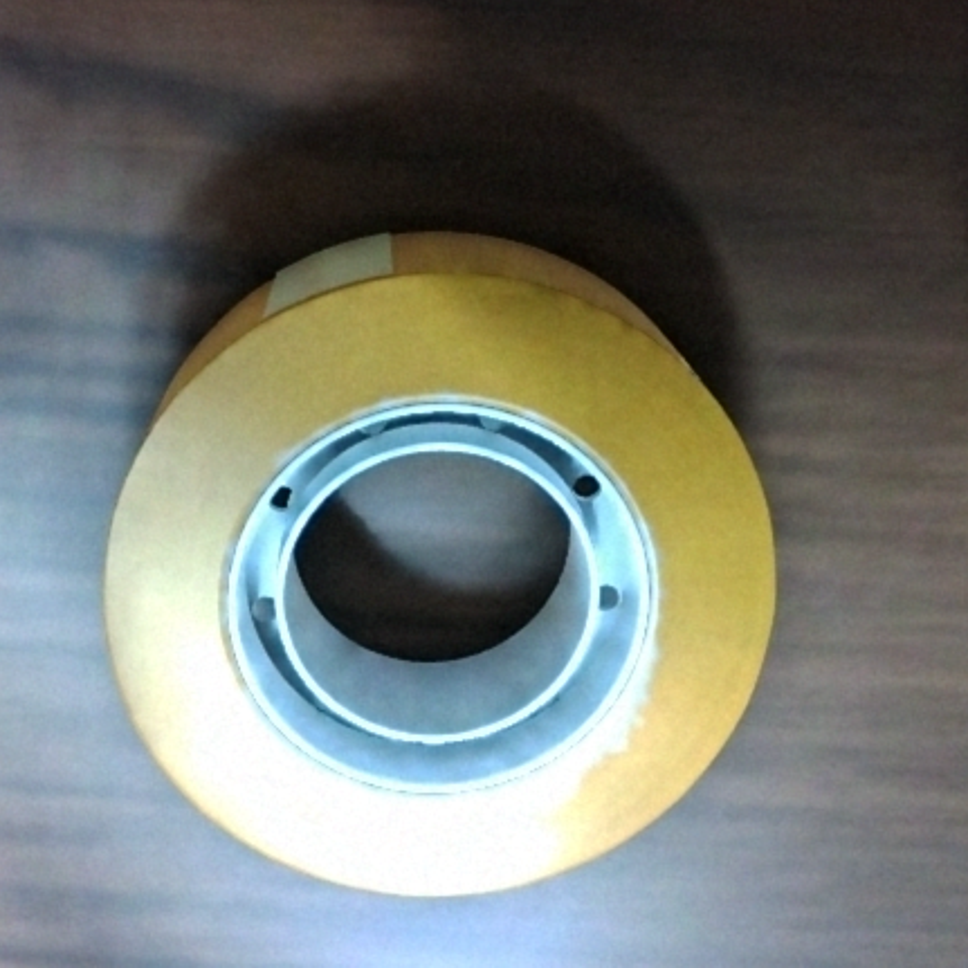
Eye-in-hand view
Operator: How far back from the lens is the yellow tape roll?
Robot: 0.114 m
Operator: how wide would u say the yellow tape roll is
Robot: 0.055 m
